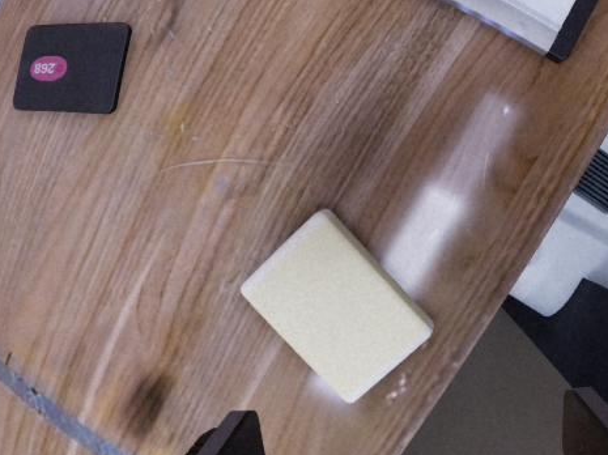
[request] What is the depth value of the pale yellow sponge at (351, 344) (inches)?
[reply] It's about 12.6 inches away.
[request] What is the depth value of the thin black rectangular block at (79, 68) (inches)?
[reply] It's about 14.0 inches away.
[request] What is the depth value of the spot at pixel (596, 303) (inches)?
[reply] It's about 26.5 inches away.
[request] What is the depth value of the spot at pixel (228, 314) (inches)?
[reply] It's about 13.9 inches away.
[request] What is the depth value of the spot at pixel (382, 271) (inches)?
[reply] It's about 12.8 inches away.
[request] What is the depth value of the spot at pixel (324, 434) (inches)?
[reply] It's about 13.6 inches away.
